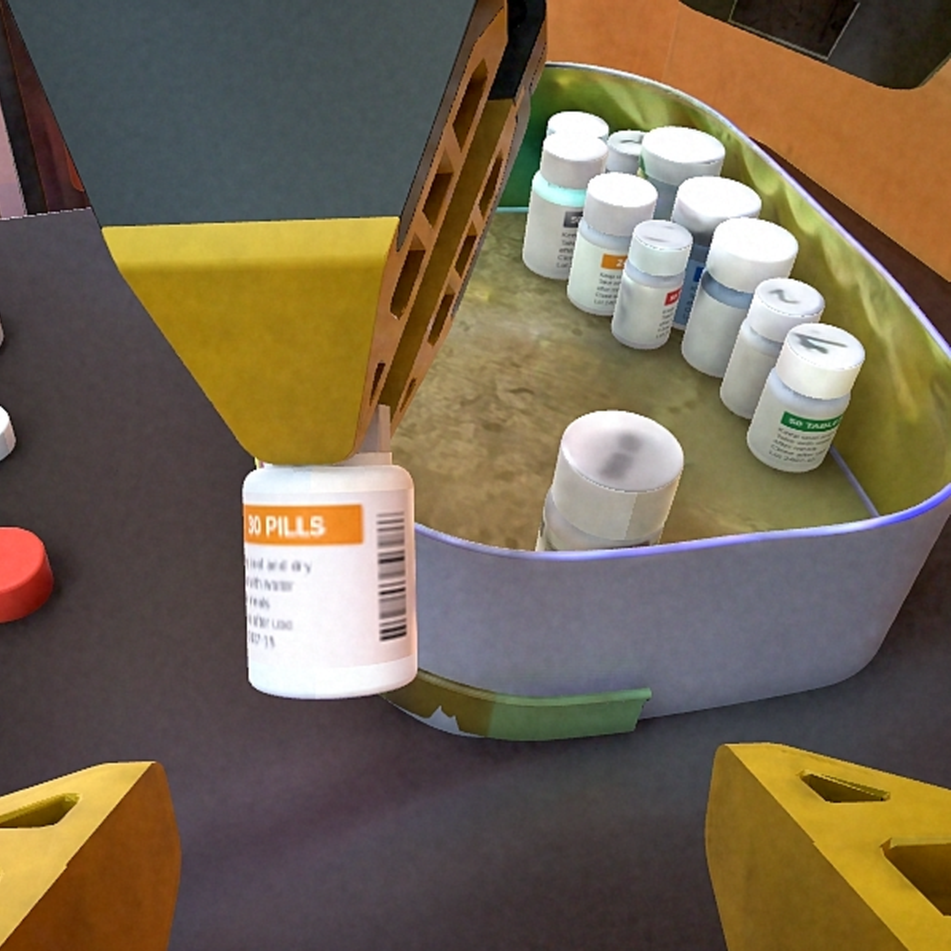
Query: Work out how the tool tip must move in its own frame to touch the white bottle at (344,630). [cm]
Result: Left 1.3 cm; down 1.4 cm; forward 4.6 cm
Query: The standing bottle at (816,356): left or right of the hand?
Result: Right
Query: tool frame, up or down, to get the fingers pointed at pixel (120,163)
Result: Up
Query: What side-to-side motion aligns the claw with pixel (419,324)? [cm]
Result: Left 0.2 cm
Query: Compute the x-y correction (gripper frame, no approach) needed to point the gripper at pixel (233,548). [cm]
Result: Left 6.6 cm; down 10.6 cm
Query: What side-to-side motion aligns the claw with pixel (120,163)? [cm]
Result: Left 3.7 cm
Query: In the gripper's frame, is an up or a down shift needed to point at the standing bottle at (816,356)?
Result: Down
